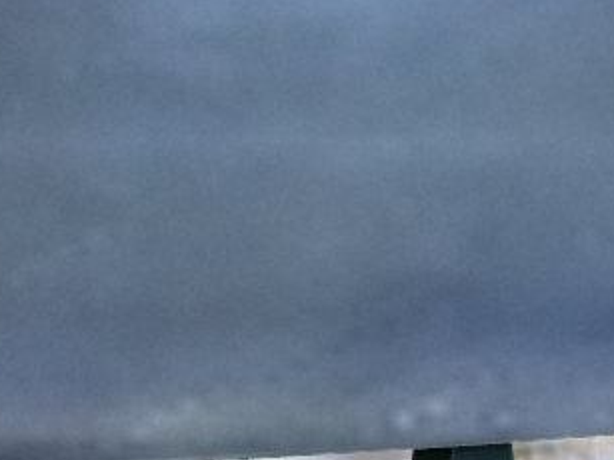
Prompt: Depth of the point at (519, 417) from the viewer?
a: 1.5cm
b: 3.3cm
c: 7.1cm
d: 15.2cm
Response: c

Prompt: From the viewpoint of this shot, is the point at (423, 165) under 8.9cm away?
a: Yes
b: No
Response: a

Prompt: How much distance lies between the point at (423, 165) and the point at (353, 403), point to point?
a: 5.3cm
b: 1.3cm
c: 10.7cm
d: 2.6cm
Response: d

